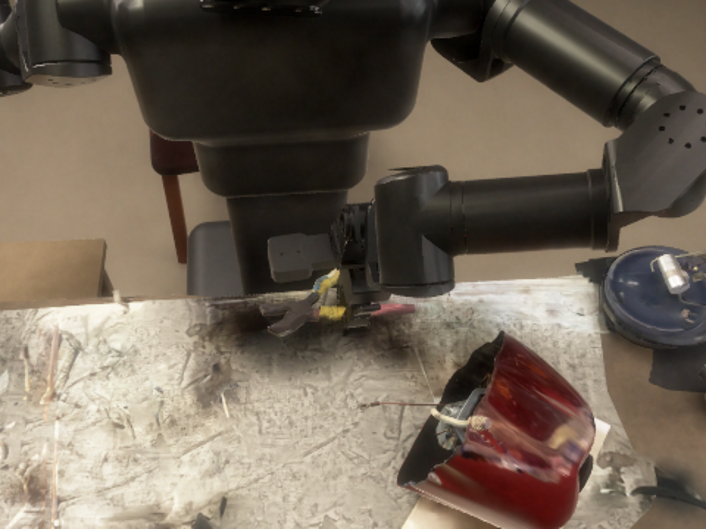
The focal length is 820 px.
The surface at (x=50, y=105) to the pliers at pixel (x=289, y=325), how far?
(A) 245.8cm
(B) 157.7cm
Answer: (B) 157.7cm
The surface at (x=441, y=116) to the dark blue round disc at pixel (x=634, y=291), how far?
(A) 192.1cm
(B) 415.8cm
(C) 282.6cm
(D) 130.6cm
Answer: (D) 130.6cm
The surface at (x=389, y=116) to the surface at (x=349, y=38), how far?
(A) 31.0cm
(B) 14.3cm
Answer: (B) 14.3cm
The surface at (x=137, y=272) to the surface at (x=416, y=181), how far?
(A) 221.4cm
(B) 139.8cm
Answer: (B) 139.8cm
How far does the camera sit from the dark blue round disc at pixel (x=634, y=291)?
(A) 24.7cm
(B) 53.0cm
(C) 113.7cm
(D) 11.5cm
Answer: (C) 113.7cm
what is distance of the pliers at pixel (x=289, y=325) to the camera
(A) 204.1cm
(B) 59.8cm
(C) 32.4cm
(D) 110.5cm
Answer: (D) 110.5cm
